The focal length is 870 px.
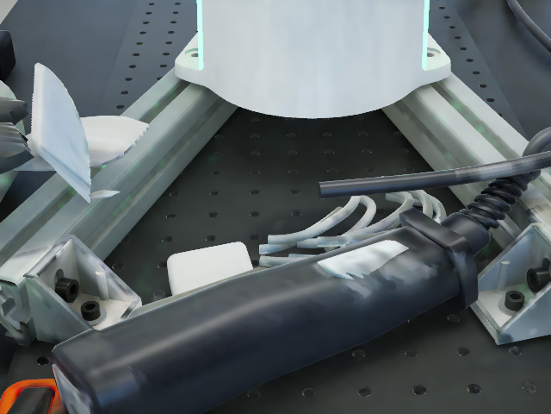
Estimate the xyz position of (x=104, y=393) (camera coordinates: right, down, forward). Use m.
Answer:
(-0.067, 0.073, 0.340)

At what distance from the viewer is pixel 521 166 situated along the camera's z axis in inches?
17.58

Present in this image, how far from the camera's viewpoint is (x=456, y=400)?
39.6 centimetres

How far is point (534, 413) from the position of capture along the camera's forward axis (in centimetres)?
38.8

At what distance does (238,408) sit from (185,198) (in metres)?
0.184

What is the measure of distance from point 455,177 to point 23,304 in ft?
0.723

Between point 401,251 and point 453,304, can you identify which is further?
point 453,304

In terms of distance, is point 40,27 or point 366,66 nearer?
point 366,66

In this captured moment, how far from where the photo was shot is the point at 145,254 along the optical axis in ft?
1.623

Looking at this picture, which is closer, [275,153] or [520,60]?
[275,153]

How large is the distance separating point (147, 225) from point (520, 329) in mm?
223

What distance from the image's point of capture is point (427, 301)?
0.418 meters

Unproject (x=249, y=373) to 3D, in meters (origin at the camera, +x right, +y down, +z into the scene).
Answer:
(-0.011, 0.072, 0.378)

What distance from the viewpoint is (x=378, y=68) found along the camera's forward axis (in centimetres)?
54.2

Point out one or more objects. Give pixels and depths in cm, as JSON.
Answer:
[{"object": "enabling switch", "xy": [127, 368], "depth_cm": 34.4}]

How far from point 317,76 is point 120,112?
184 millimetres

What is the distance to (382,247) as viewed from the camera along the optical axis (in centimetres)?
41.2

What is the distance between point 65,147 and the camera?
42.3cm
